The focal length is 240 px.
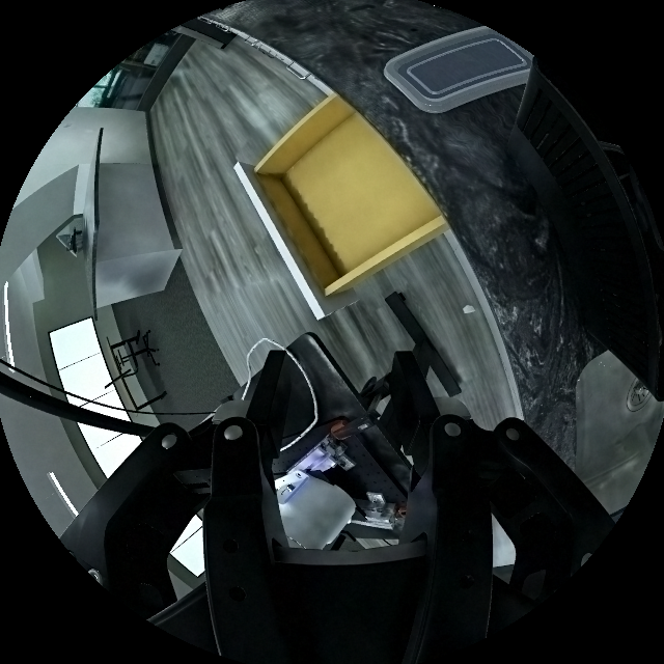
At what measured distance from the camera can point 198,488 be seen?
2.00 inches

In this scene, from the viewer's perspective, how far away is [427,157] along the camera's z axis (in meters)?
0.21

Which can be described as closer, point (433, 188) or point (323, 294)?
point (433, 188)

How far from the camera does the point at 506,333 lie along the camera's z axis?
0.23m

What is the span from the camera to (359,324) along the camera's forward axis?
1305 millimetres

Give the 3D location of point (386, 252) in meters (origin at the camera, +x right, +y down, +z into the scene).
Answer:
(0.085, -0.124, 0.348)

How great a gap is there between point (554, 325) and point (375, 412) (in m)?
0.28

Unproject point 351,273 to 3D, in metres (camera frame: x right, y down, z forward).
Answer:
(0.032, -0.098, 0.387)

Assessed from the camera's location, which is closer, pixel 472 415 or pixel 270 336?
pixel 472 415

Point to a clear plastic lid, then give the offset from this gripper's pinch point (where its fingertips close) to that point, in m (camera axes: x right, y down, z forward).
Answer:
(415, 80), offset (0.107, -0.350, 0.070)

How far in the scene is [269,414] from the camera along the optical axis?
0.06 metres

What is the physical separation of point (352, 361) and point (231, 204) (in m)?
1.44

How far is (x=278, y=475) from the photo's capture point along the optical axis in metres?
0.48

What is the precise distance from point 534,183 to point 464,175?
0.09 meters

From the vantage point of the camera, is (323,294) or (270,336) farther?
(270,336)

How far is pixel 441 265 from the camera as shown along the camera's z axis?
1.00 metres

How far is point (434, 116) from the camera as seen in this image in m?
0.19

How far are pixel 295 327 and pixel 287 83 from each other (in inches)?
71.00
